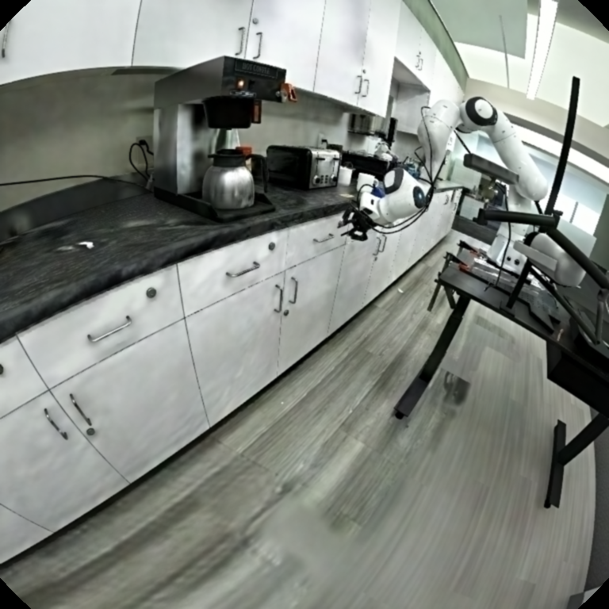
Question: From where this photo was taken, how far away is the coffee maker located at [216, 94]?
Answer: 52.0 centimetres.

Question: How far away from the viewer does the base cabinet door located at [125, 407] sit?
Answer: 62.9 centimetres.

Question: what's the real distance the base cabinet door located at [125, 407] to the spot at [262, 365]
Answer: 59.2 centimetres.

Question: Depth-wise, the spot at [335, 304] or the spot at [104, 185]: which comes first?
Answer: The spot at [104, 185].

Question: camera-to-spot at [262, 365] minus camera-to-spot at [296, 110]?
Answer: -25.2 centimetres.

